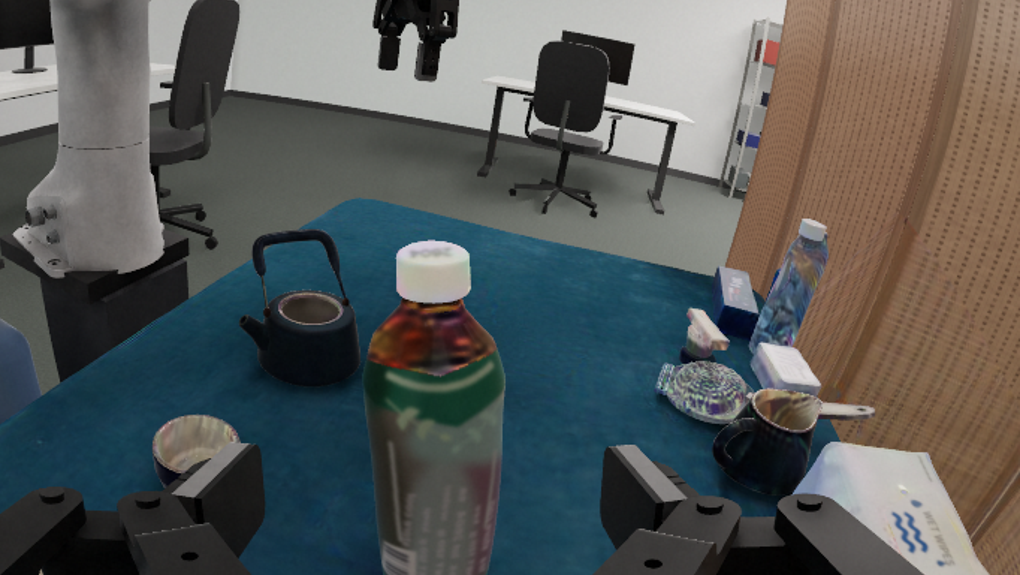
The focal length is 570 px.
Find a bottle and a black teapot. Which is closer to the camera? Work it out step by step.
Bottle: pixel (415, 473), depth ≈ 22.5 cm
Black teapot: pixel (326, 333), depth ≈ 46.6 cm
Comparison: 22.5 < 46.6
Closer to the camera: bottle
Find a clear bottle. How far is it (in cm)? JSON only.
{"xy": [811, 268], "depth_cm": 56.6}
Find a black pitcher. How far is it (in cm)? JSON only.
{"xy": [779, 452], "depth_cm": 38.1}
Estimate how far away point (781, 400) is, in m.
0.440
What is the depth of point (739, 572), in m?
0.076
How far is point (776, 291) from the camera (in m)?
0.599
